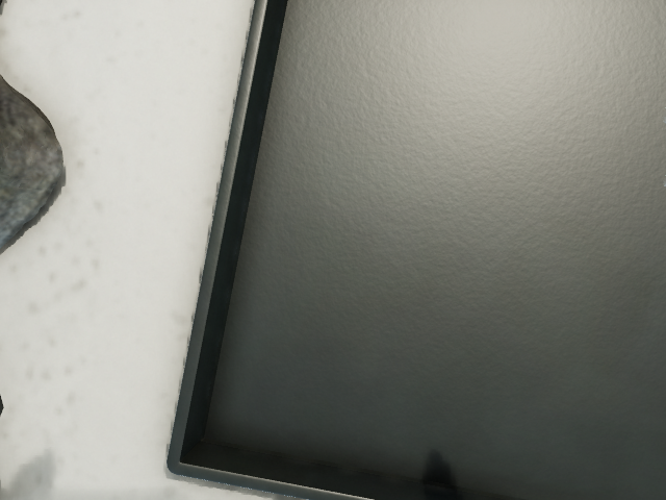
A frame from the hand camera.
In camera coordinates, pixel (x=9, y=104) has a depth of 208 millimeters.
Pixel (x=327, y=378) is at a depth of 220 millimeters.
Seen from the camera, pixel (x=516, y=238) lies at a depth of 220 millimeters.
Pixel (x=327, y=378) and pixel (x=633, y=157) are 100 millimeters apart.
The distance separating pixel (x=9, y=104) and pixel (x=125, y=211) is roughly 40 millimeters.
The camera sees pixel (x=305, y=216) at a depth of 219 millimeters.
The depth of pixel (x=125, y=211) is 224 millimeters.
